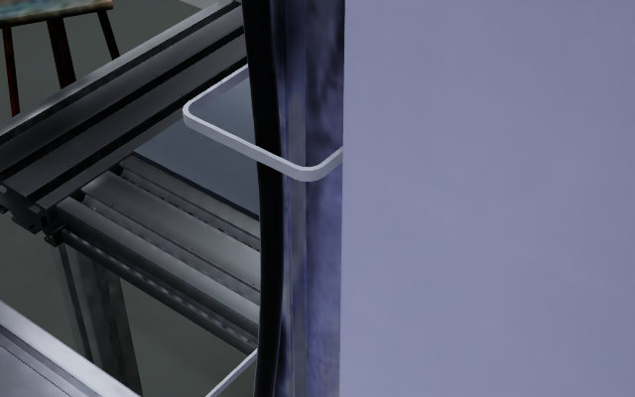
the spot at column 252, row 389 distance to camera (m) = 1.371
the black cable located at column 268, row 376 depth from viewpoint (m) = 0.343
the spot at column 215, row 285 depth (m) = 0.467
